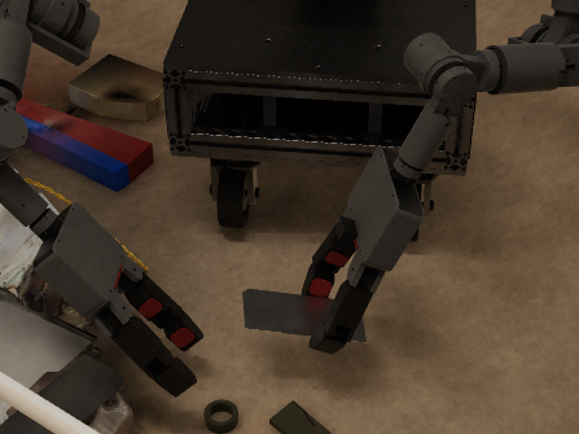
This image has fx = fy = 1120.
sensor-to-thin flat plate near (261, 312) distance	1.77 m
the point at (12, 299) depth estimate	1.95 m
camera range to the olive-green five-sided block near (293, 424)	1.76 m
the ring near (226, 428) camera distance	1.76 m
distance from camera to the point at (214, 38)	1.91 m
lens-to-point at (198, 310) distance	1.98 m
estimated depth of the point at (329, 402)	1.81 m
